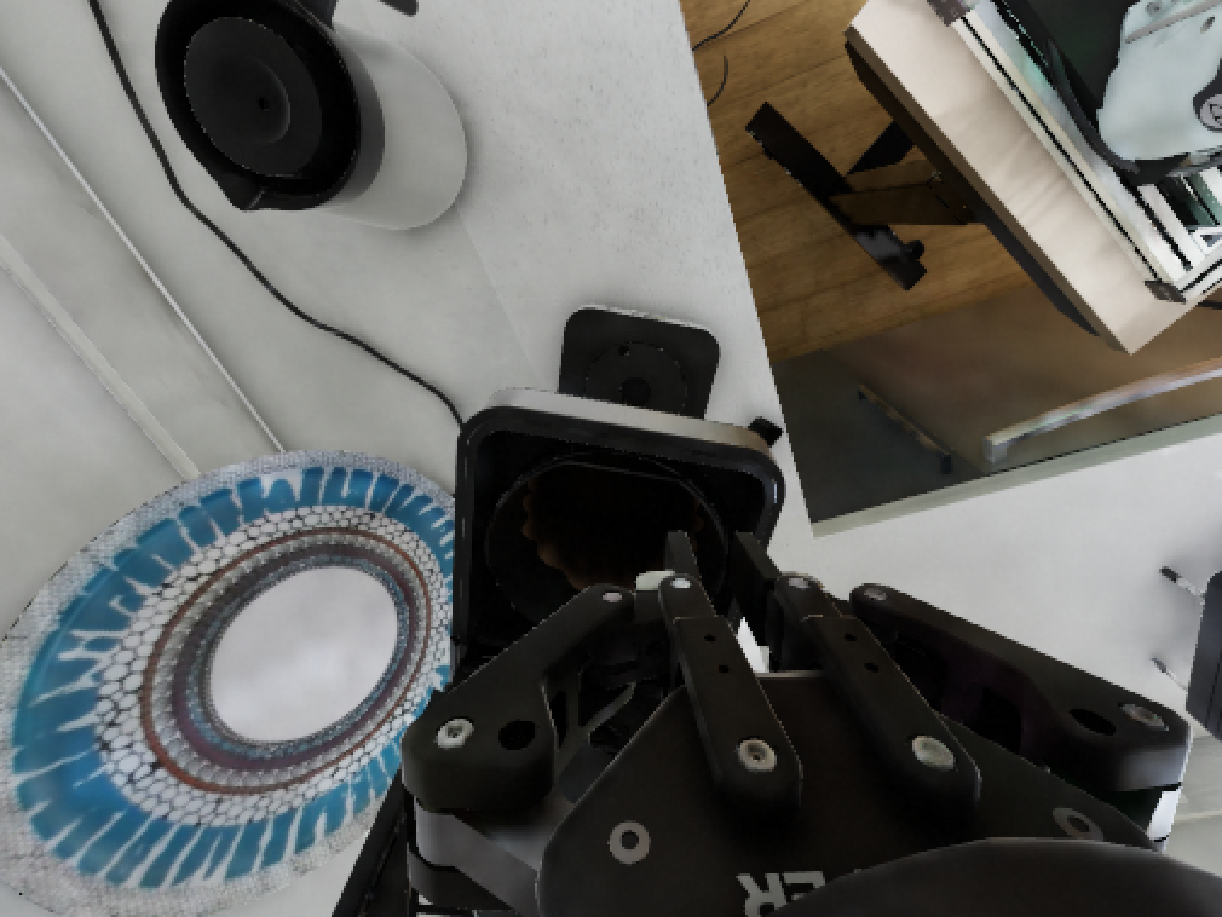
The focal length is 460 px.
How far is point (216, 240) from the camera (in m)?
0.512
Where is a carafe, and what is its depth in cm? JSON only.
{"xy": [407, 122], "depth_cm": 36.9}
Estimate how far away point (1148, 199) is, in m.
0.549
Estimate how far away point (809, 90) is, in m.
1.198
